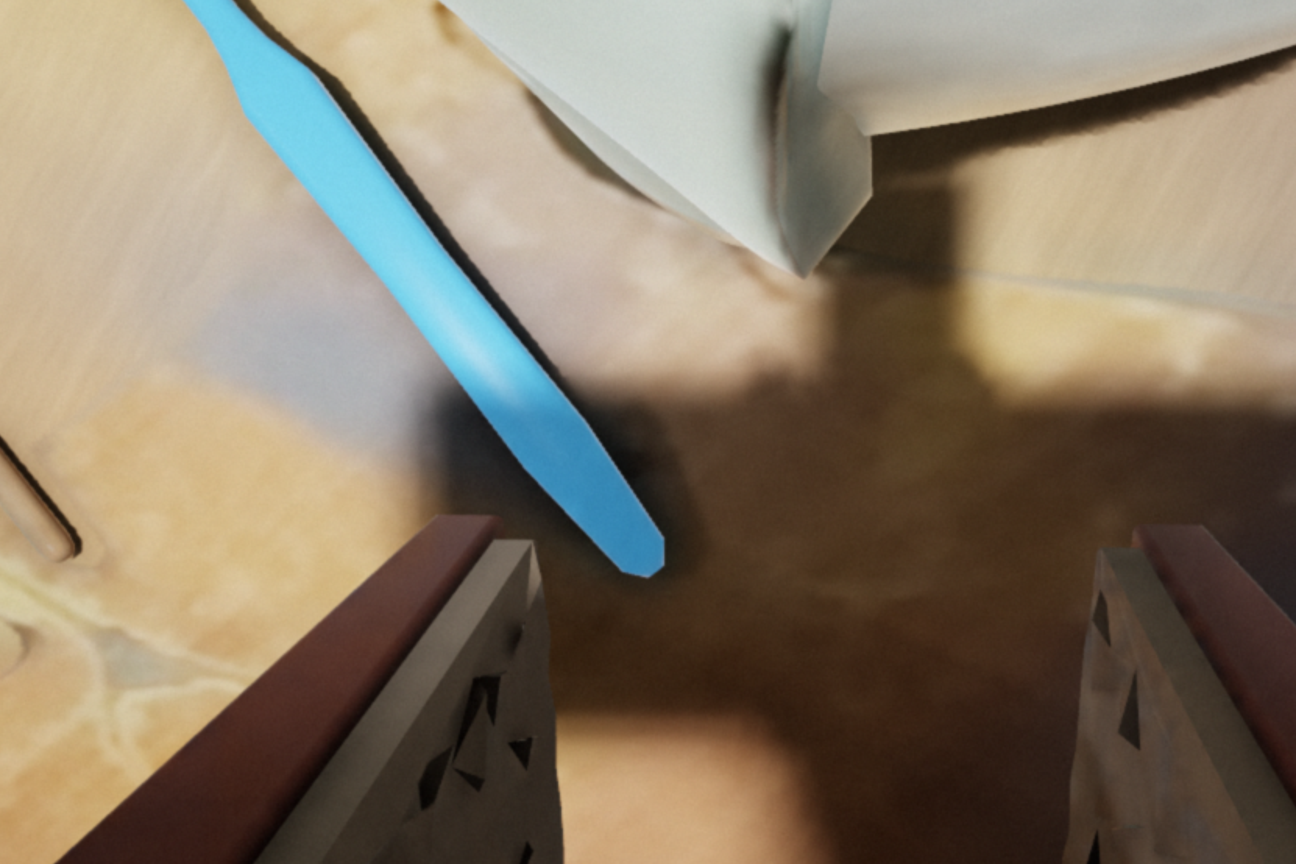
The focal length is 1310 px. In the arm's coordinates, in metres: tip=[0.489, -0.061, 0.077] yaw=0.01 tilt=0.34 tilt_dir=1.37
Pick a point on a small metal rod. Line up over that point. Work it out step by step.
Small metal rod: at (27, 520)
Where the gripper would land: (768, 576)
Gap right in the picture ≈ -0.132 m
Gap up in the picture ≈ 0.009 m
Picture right, in the arm's axes = (cos(yaw), sin(yaw)) = (cos(0.01), sin(0.01)) = (1.000, 0.010)
Picture up, in the arm's axes = (-sin(yaw), cos(yaw)) = (-0.010, 1.000)
Move = gap right · picture right + gap up · picture up = -0.132 · (1.000, 0.010) + 0.009 · (-0.010, 1.000) = (-0.132, 0.008) m
Goal = tip + move = (0.489, -0.061) + (-0.132, 0.008) = (0.357, -0.053) m
Length of the move = √((-0.132)² + 0.008²) = 0.132 m
Lined up before the move (within 0.02 m)? 0.132 ≥ 0.02, so no
